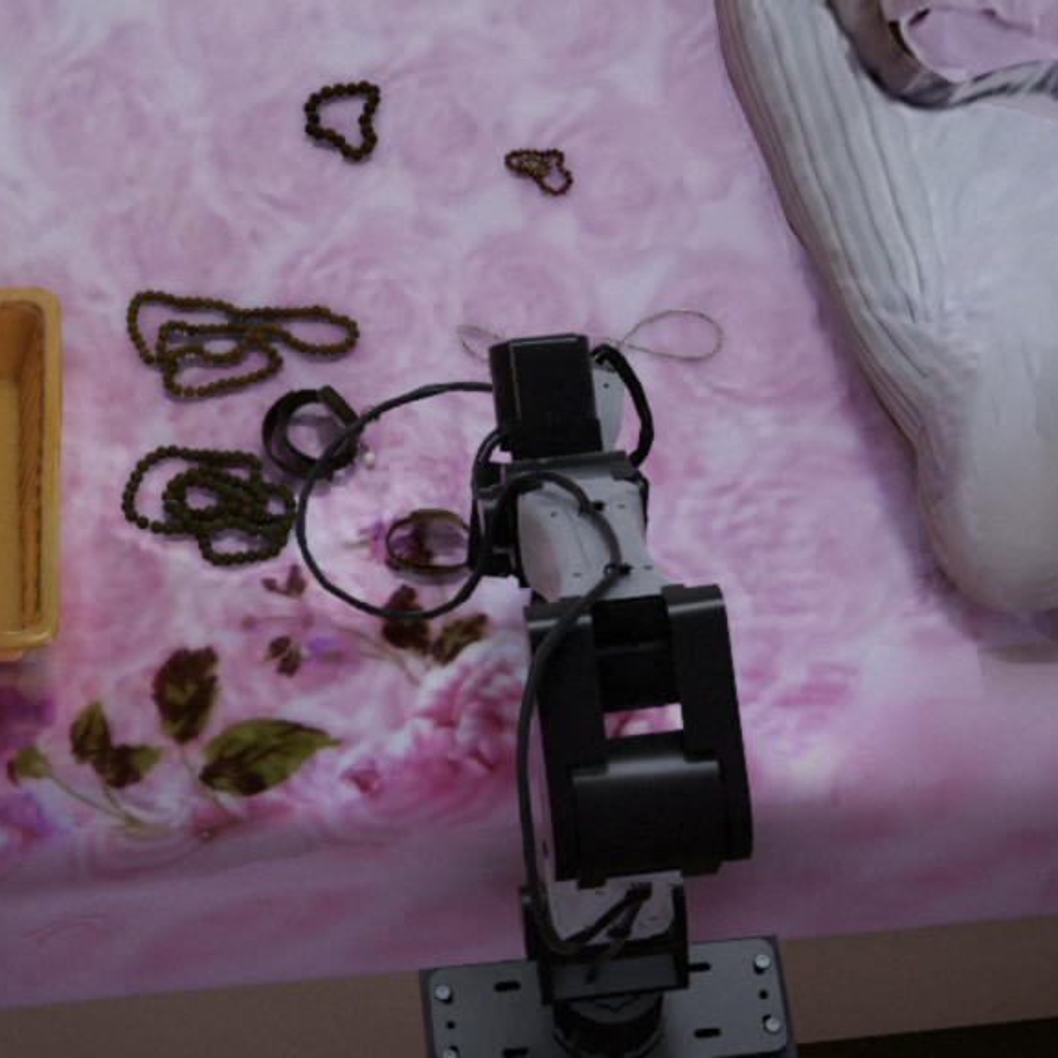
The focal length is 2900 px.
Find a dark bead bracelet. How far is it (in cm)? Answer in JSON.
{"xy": [307, 107], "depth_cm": 203.0}
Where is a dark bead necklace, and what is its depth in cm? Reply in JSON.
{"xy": [201, 533], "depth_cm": 185.4}
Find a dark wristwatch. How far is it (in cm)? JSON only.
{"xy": [333, 399], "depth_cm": 186.7}
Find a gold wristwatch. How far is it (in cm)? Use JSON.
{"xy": [449, 524], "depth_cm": 183.6}
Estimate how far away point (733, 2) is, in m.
2.004
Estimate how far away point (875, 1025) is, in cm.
219.9
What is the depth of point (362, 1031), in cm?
209.9
